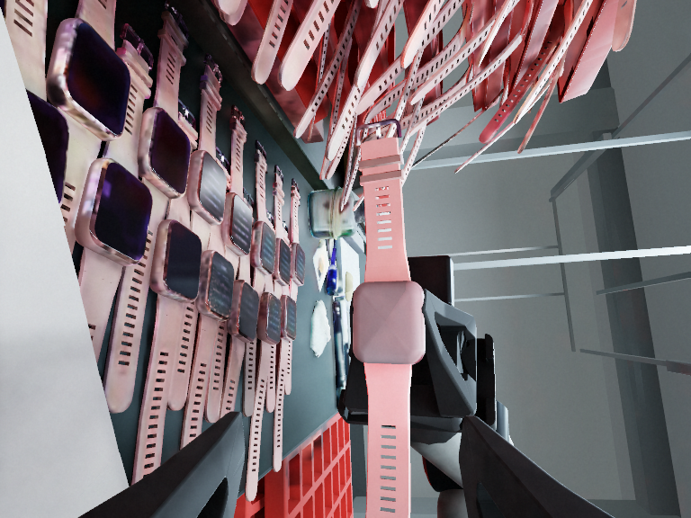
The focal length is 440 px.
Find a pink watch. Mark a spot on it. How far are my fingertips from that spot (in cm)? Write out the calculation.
Where the fingertips would meet: at (352, 433), depth ≈ 10.9 cm
Pink watch: at (389, 313), depth ≈ 22.6 cm
Forward = object depth − fingertip depth = 22.6 − 10.9 = 11.7 cm
Right of the fingertips ≈ 2.1 cm
Down from the fingertips ≈ -1.5 cm
Straight-line distance = √(forward² + right² + down²) = √(11.7² + 2.1² + (-1.5)²) = 12.0 cm
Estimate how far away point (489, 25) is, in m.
0.27
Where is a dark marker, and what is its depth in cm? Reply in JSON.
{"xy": [340, 342], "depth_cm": 68.6}
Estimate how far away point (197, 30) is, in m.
0.30
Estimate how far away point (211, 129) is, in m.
0.32
